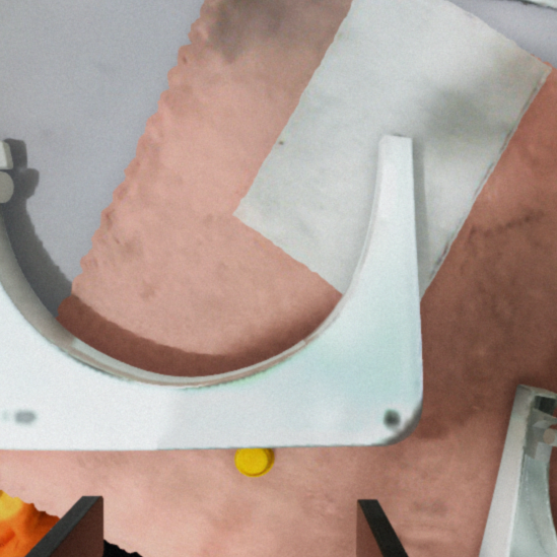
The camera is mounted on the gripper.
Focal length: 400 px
the surface at (x=33, y=54) distance to camera - 19.3 cm
the flat white wipe at (x=315, y=179) depth value - 18.9 cm
distance from camera to the surface at (x=379, y=467) - 18.7 cm
the surface at (x=399, y=97) z distance from camera - 19.1 cm
estimated depth of the surface at (x=264, y=105) - 19.2 cm
the surface at (x=112, y=496) depth (from camera) - 18.4 cm
the surface at (x=198, y=548) depth from viewpoint - 18.4 cm
distance from camera to the surface at (x=315, y=90) - 19.0 cm
